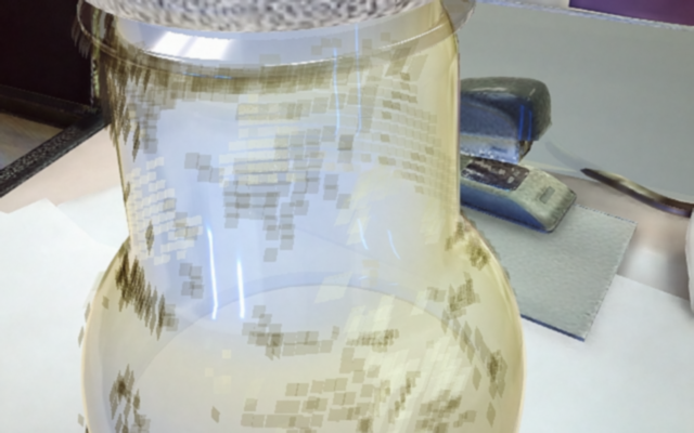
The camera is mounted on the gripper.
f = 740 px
The distance from the camera to point (47, 290) exceeds that to point (611, 431) by 62 mm.
Looking through the camera, point (22, 199) is about 361 mm away.
The segment joining the stapler at (489, 160) and point (645, 398) has a length of 137 mm.
Point (658, 205) has a depth from the camera of 341 mm.
The stapler at (489, 160) appears at a camera distance of 349 mm.
In terms of distance to the camera, between point (645, 398) and point (76, 117) the larger belongs to point (76, 117).
Measured from the camera, point (53, 157) is 390 mm away.
